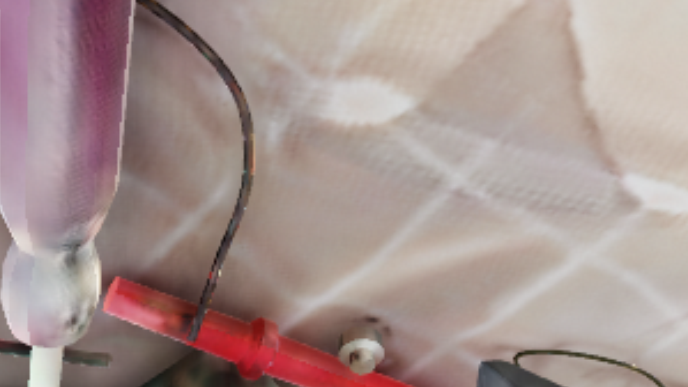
Where along the depth axis is pixel (10, 183), counting from the camera?

Around 157mm

From where the camera is, is pixel (661, 120) the more distant one compared to the purple clear screwdriver seen at (35, 146)?

Yep

Camera-wise, pixel (258, 369) or pixel (325, 24), which is closer?

Pixel (325, 24)

does pixel (511, 385) sit closer to the lens than pixel (113, 243) does

Yep

So how far is pixel (511, 385) from the purple clear screwdriver seen at (35, 146)?

Around 95mm

how far pixel (258, 369) from pixel (113, 243)

Around 44mm

depth of pixel (136, 192)

Around 193mm

What is the distance between pixel (136, 192) and pixel (10, 183), measured point to point?

Around 38mm

